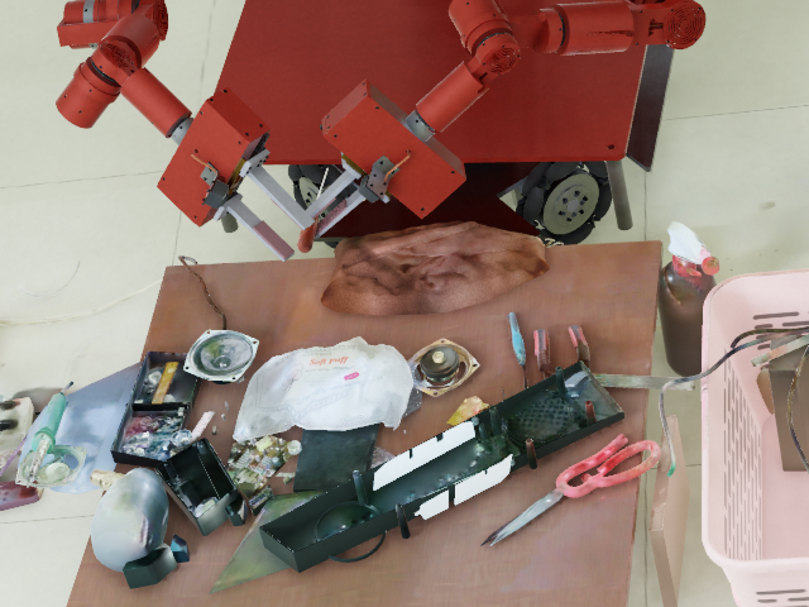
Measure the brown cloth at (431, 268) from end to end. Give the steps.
Real size ≈ 27.6 cm
Opposite edges: (327, 286), (544, 250)
Size in pixels = √((544 − 327)² + (286 − 250)²) = 220 px
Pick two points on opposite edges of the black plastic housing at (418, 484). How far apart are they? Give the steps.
Real size ≈ 44.5 cm
Opposite edges: (277, 557), (605, 389)
Size in pixels = √((605 − 277)² + (557 − 389)²) = 369 px
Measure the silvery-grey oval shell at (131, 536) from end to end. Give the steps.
Real size ≈ 13.8 cm
Opposite edges: (124, 475), (138, 588)
Size in pixels = √((138 − 124)² + (588 − 475)²) = 114 px
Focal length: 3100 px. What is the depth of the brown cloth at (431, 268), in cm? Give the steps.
Distance from the camera = focal length × real size ÷ size in pixels = 3100 × 27.6 ÷ 220 = 388.9 cm
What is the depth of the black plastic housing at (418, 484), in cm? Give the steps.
Distance from the camera = focal length × real size ÷ size in pixels = 3100 × 44.5 ÷ 369 = 373.8 cm
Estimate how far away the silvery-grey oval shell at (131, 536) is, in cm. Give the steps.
Distance from the camera = focal length × real size ÷ size in pixels = 3100 × 13.8 ÷ 114 = 375.3 cm
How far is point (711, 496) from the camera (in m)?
3.450
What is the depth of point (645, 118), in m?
4.069
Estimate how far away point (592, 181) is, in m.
4.047
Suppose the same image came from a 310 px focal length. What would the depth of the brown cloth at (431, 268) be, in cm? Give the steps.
Distance from the camera = focal length × real size ÷ size in pixels = 310 × 27.6 ÷ 220 = 38.9 cm
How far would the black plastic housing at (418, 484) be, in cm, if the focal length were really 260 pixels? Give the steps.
Distance from the camera = focal length × real size ÷ size in pixels = 260 × 44.5 ÷ 369 = 31.4 cm
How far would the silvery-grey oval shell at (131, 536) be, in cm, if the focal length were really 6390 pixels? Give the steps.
Distance from the camera = focal length × real size ÷ size in pixels = 6390 × 13.8 ÷ 114 = 773.5 cm
